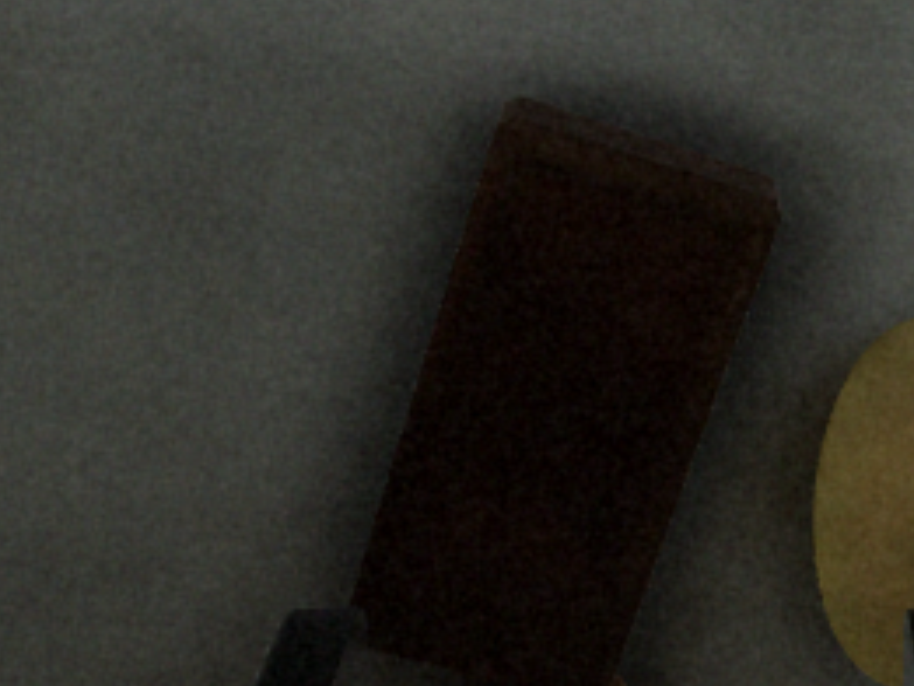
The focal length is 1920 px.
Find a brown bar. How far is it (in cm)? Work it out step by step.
Pixel: (632, 344)
Edge pixels: (420, 364), (696, 451)
Size in pixels = √((696 − 420)² + (451 − 364)²) = 289 px
Real size ≈ 3.3 cm
Depth = focal length × real size ÷ size in pixels = 1920 × 3.3 ÷ 289 = 21.9 cm
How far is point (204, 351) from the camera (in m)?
0.223
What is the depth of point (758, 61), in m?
0.212
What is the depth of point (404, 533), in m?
0.220
